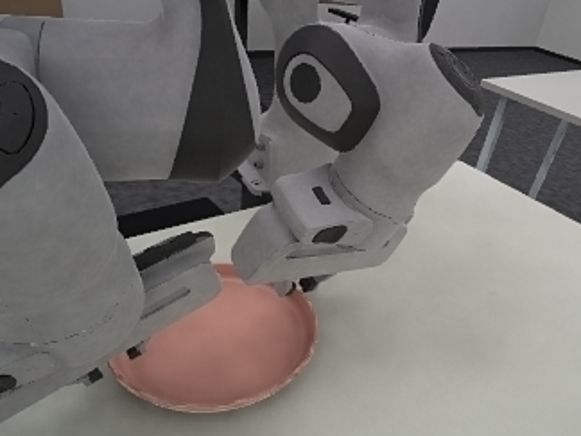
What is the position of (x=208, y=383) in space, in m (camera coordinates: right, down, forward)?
(-0.070, 0.151, 0.453)

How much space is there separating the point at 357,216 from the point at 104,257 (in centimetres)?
21.6

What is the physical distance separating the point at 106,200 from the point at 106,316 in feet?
0.252

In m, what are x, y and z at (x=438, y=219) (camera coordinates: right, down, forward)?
(0.242, 0.003, 0.751)

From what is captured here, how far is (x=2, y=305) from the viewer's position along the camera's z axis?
0.819 ft

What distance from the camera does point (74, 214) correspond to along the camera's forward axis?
23.6 centimetres

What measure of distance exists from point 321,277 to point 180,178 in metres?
0.266

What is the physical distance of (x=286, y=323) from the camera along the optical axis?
0.523m

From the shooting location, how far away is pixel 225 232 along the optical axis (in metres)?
0.674

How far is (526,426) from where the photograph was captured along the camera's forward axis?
42.5 centimetres

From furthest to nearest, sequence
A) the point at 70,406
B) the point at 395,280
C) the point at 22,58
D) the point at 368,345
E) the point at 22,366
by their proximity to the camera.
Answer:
the point at 395,280 > the point at 368,345 > the point at 70,406 > the point at 22,366 > the point at 22,58

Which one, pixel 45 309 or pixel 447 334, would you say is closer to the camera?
pixel 45 309

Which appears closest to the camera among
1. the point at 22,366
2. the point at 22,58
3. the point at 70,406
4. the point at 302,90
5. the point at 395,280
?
the point at 22,58

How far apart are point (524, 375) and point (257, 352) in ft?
0.930

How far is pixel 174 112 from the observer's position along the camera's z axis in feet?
0.942

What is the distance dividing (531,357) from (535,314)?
82 mm

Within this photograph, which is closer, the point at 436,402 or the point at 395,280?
the point at 436,402

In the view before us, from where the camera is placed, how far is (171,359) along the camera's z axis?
475 millimetres

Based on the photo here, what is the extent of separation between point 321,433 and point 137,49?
0.327 m

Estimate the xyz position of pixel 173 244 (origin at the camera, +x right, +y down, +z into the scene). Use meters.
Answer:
(-0.081, 0.020, 0.367)

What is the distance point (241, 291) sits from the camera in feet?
1.852

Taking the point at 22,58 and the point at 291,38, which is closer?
the point at 22,58

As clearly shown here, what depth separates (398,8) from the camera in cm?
46.5
